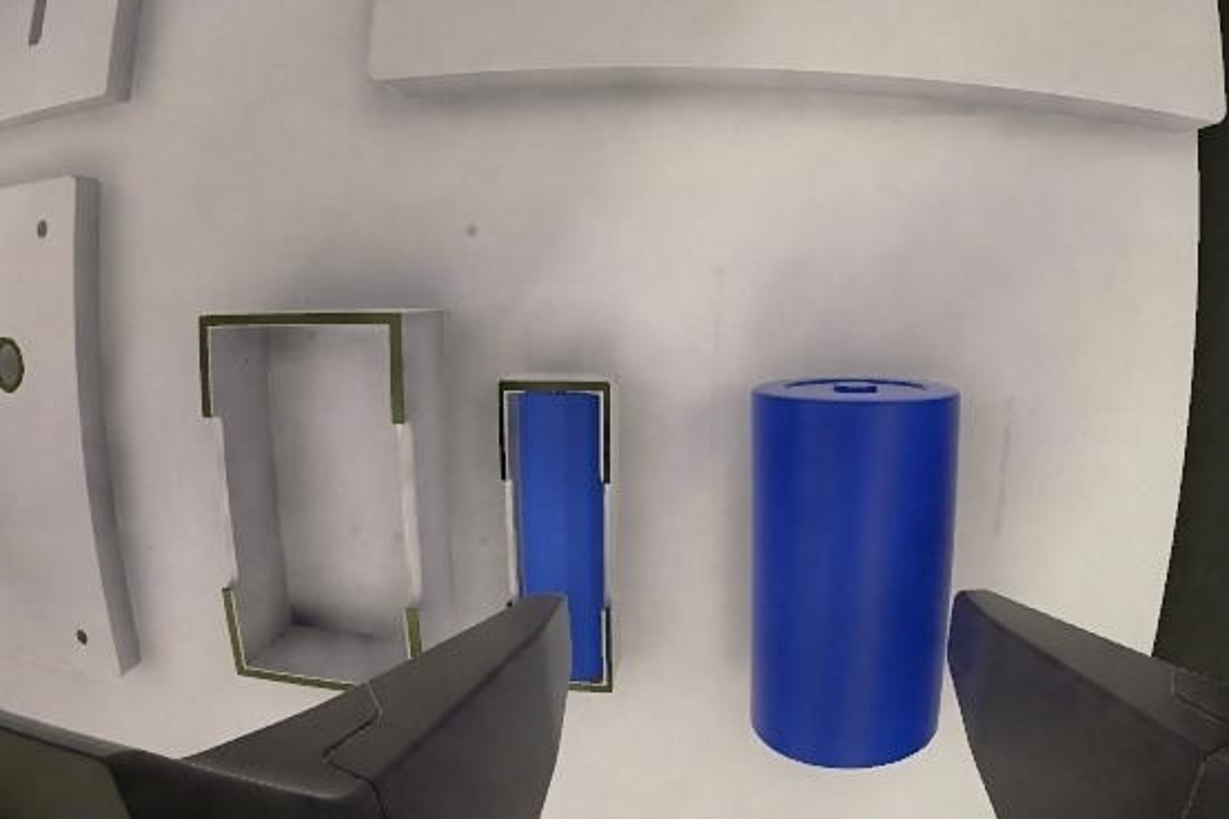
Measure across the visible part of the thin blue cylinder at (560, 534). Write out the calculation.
Real size ~ 1.4 cm
Endpoints: (521, 535), (603, 533)
Size in the image = sqrt((603 - 521)**2 + (535 - 533)**2) = 82 px
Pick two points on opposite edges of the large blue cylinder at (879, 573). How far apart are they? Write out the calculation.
Real size ~ 3.1 cm
Endpoints: (749, 573), (951, 573)
Size in the image = 951 - 749 = 202 px
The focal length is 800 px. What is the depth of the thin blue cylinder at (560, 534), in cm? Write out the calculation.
Depth = focal length * real size / size in the image = 800 * 1.4 / 82 = 13.7 cm
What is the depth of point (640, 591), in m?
0.14
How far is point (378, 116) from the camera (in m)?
0.13
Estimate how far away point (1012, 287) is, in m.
0.14
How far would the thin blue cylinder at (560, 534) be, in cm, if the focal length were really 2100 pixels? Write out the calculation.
Depth = focal length * real size / size in the image = 2100 * 1.4 / 82 = 35.9 cm
